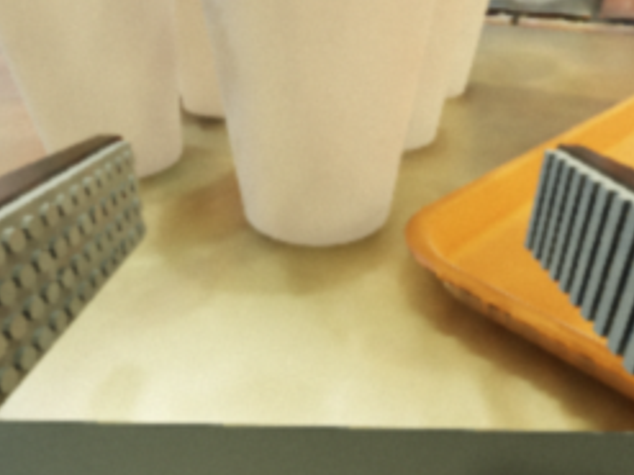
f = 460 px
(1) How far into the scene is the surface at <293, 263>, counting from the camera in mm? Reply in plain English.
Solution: 158 mm, roughly.
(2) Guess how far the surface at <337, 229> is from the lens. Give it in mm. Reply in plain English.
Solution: Close to 163 mm.
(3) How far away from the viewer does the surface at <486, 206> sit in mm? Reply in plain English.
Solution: Looks like 171 mm.
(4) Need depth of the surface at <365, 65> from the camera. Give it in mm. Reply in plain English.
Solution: Maybe 128 mm.
